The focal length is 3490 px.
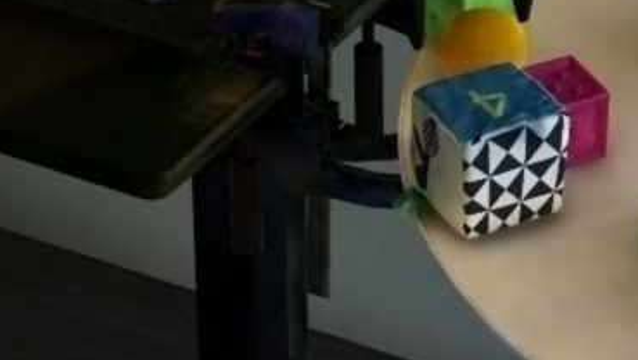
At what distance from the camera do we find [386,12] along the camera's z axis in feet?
9.111

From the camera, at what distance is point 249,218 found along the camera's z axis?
2700mm

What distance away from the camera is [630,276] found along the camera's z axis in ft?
7.516

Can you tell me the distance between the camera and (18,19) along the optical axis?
2.638m

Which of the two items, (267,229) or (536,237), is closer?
(536,237)

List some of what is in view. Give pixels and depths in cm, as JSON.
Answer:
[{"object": "blue number cube", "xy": [500, 125], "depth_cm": 229.0}]

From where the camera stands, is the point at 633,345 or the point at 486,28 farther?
the point at 486,28

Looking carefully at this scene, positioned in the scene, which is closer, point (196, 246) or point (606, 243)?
point (606, 243)

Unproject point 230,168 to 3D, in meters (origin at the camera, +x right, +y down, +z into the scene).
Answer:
(-0.068, -0.009, 2.688)

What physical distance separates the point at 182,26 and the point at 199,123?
4.65 inches

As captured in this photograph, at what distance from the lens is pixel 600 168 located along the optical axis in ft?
7.862

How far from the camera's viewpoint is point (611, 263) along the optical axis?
2.303 metres

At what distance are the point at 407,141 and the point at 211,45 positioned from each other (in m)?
0.222

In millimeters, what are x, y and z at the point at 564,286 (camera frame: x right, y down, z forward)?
(160, 69, 2282)

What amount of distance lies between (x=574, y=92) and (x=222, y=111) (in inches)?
11.16

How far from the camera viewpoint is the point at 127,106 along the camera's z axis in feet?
8.309

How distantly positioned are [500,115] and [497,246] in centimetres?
8.9

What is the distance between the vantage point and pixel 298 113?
259.5 cm
